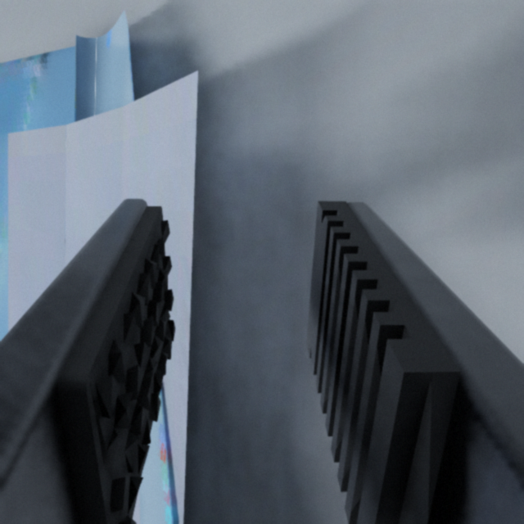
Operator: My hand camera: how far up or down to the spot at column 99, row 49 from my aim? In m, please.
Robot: Should be 0.029 metres up.
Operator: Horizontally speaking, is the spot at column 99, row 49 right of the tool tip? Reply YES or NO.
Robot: NO
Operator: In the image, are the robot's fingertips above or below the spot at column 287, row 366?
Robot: In the image, the robot's fingertips are above the spot at column 287, row 366.
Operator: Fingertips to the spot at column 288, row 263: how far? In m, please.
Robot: I estimate 0.052 metres.
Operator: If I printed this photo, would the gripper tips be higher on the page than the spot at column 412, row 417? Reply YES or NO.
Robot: YES.
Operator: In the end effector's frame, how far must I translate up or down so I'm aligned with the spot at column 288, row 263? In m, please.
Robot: Shift 0.020 metres down.
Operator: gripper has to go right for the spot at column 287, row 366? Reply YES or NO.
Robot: YES
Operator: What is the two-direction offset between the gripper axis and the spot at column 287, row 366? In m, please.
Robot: Go 0.011 metres right and 0.045 metres down.
